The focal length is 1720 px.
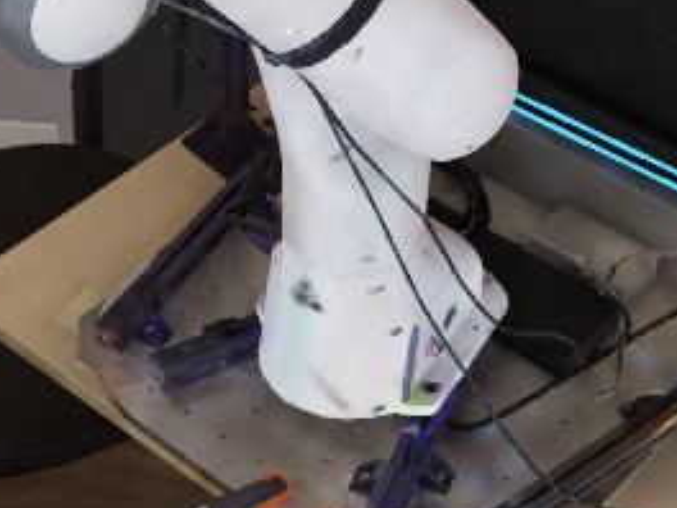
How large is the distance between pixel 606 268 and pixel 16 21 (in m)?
0.783

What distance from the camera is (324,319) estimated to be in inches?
52.30

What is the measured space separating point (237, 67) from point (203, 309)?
0.248 metres

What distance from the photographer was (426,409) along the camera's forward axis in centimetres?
138.1

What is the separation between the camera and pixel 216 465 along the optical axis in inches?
55.11

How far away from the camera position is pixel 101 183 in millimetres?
2070

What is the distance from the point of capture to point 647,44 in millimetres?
1483

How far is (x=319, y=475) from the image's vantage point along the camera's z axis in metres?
1.396

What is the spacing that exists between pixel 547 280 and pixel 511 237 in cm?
9.2

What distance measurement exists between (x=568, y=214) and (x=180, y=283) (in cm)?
36.0

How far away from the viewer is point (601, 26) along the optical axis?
1.508 m

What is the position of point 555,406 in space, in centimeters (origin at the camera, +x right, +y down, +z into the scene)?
(18.2, 12.8, 145.6)

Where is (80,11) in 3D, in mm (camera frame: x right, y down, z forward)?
(-132, -124, 879)

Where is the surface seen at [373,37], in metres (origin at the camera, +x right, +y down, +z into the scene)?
(0.022, -0.138, 1.095)

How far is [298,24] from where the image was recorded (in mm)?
1077

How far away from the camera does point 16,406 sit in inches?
71.87

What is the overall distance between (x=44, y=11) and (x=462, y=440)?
2.189ft

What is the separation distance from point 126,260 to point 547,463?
0.432 metres
